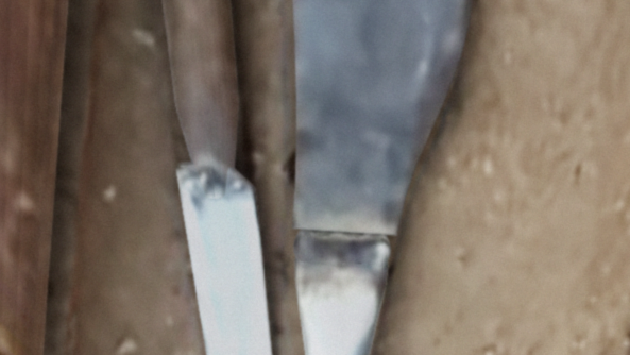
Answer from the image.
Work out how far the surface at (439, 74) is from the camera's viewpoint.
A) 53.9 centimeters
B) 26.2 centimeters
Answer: B
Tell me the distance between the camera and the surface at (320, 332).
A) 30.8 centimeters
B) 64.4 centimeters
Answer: A
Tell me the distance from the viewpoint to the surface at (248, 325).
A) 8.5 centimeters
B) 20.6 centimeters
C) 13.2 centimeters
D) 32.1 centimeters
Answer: D
